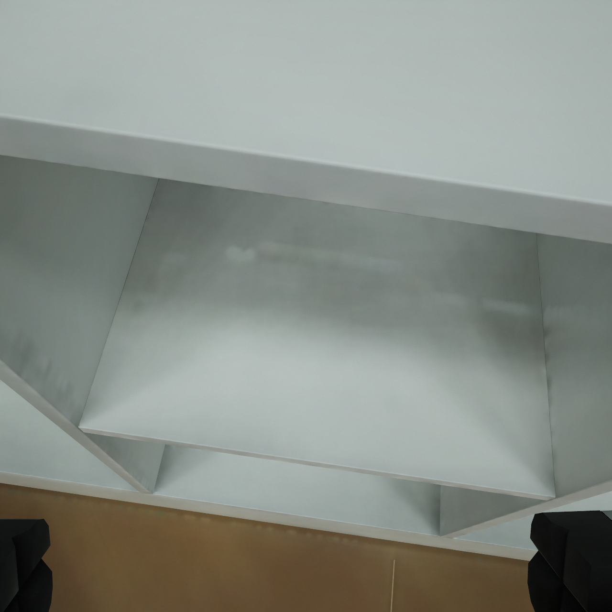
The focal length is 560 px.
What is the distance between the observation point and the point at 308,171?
0.10m

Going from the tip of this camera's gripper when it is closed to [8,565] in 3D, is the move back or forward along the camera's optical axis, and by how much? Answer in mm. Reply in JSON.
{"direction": "back", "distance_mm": 17}

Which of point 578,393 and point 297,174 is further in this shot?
point 578,393

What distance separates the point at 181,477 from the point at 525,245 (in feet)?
1.20

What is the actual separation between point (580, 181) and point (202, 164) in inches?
2.68

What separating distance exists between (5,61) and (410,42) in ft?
0.26

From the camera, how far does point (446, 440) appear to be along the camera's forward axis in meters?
0.32

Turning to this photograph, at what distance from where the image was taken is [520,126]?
10.5cm

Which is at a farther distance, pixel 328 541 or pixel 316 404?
pixel 328 541

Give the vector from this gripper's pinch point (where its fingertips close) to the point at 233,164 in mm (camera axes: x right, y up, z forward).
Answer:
(-11, 66, 9)

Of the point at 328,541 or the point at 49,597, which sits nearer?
the point at 49,597

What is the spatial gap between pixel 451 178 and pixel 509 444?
0.26 meters

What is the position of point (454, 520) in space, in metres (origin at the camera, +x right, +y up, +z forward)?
(0.128, -0.184, 0.480)

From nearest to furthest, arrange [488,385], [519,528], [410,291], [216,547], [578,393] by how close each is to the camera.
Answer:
[578,393], [488,385], [410,291], [519,528], [216,547]

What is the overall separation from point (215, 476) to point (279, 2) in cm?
47.7

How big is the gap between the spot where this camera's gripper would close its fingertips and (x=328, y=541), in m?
0.55

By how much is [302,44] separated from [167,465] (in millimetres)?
485

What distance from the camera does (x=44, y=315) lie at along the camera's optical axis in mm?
252

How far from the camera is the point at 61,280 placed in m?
0.27

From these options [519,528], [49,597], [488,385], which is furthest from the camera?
[519,528]

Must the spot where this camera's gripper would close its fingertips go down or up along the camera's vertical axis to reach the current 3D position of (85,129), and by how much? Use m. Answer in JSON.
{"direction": "up", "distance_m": 0.072}

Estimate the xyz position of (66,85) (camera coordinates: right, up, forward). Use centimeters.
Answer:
(-4.4, 4.0, 10.2)

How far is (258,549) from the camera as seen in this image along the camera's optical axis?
58.9 cm

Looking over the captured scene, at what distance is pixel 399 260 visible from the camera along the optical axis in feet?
1.23

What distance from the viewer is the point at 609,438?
26.7 centimetres

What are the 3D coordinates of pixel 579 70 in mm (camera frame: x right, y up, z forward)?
(55, 48, 113)

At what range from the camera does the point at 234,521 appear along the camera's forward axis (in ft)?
1.97
